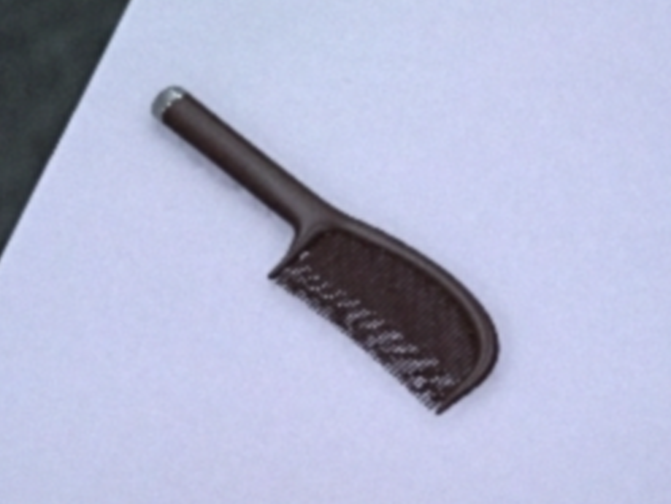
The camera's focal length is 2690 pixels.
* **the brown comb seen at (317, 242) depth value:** 45.4 inches
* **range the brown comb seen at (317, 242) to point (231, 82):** 4.2 inches
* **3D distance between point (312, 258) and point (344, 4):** 6.0 inches
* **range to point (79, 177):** 47.2 inches
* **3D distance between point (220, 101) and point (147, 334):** 5.2 inches
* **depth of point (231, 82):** 48.1 inches
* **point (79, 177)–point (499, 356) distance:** 8.5 inches
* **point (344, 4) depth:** 48.9 inches
